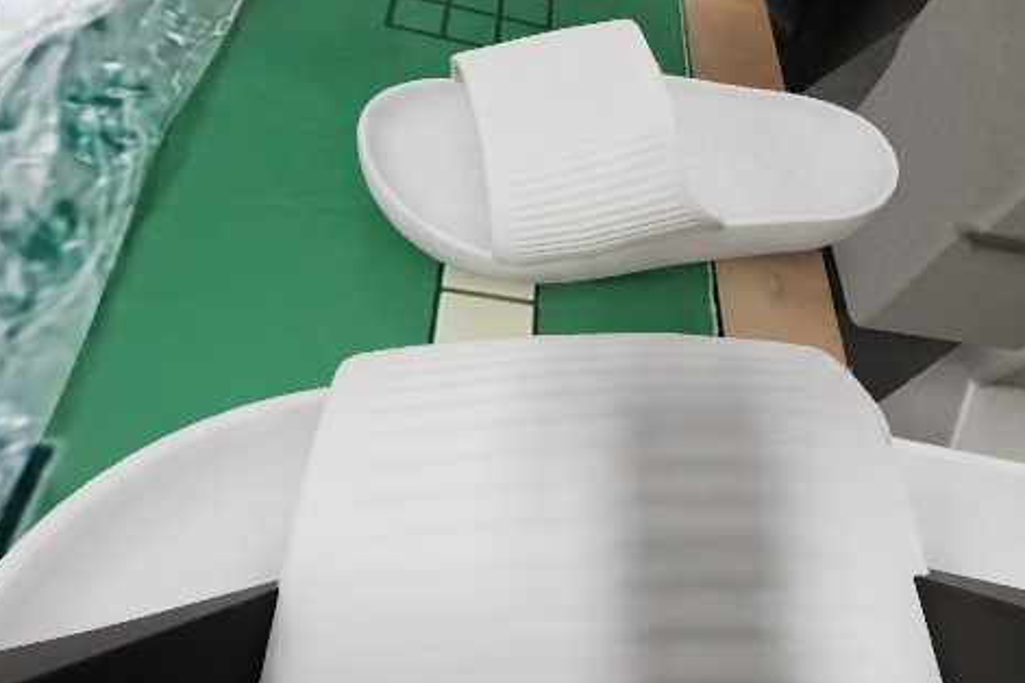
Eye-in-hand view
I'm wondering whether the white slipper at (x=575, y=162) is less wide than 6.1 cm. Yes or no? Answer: No
